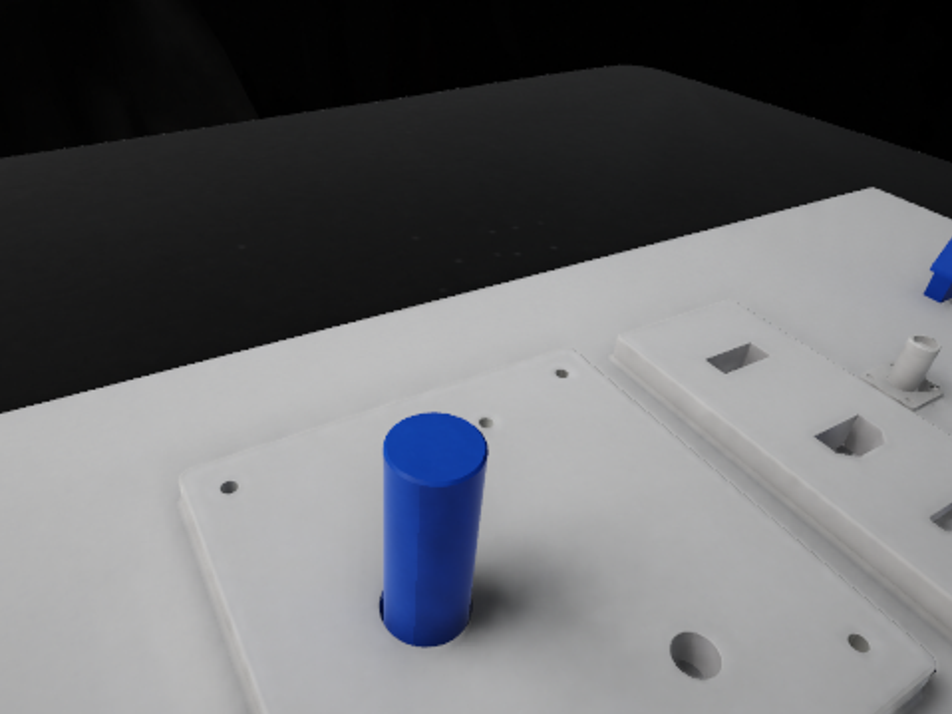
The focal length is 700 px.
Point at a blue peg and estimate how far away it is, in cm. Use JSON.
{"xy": [418, 599], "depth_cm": 11.7}
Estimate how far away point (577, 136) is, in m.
0.390
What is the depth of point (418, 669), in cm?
12.0
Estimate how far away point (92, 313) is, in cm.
22.5
